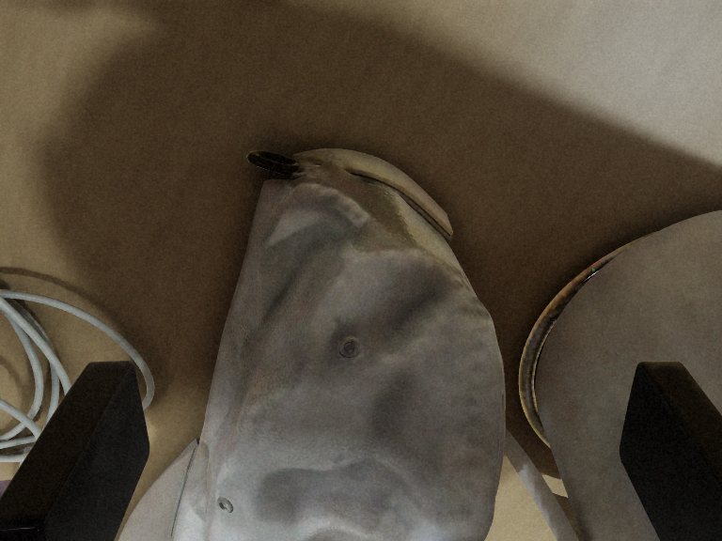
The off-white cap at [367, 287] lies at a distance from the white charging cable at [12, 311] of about 0.14 m.
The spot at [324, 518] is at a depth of 0.20 m.
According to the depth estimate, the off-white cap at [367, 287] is 0.19 m from the camera.
